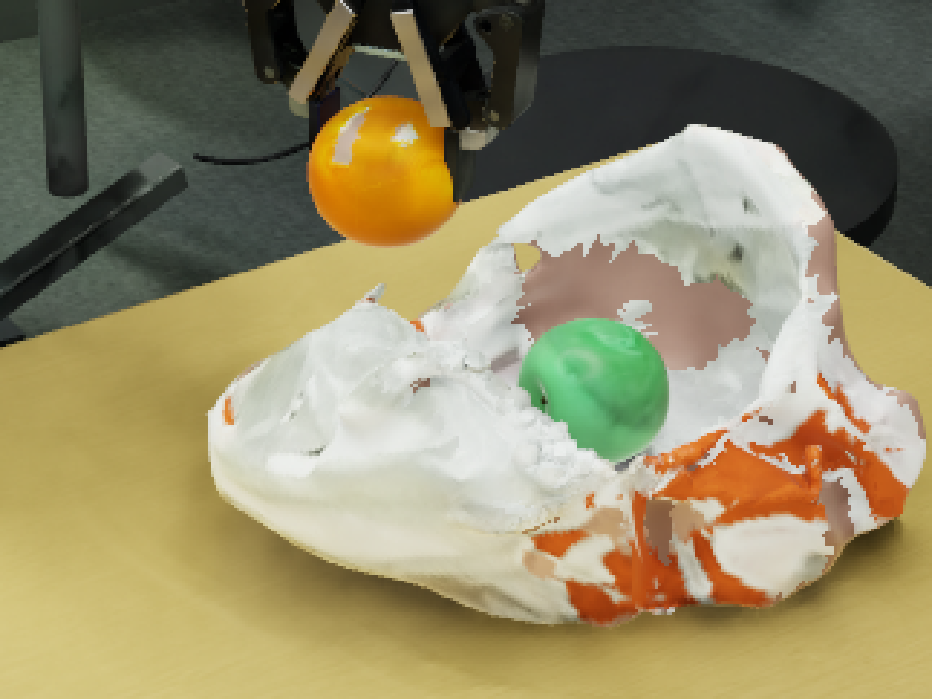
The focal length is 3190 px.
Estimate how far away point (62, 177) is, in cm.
215.2
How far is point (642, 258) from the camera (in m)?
1.754
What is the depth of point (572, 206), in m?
1.714
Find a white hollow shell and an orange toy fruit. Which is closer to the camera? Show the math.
White hollow shell: pixel (647, 246), depth: about 174.9 cm
Orange toy fruit: pixel (353, 177), depth: about 145.7 cm
Compare the depths: 145.7 < 174.9
Closer: orange toy fruit
